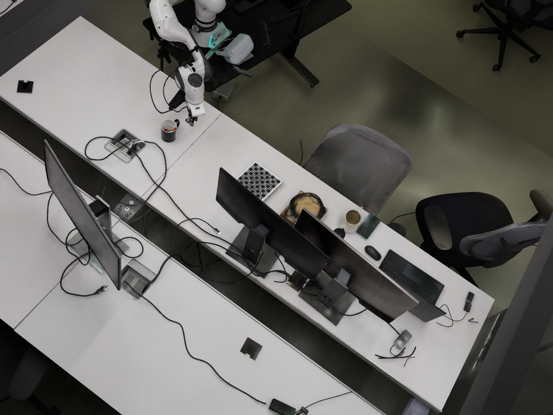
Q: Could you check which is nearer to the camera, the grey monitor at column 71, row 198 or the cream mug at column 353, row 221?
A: The grey monitor
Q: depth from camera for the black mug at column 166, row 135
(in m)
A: Roughly 2.88 metres
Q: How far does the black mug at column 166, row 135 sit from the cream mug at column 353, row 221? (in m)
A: Roughly 1.05 metres
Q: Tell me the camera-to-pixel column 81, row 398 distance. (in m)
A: Roughly 3.01 metres
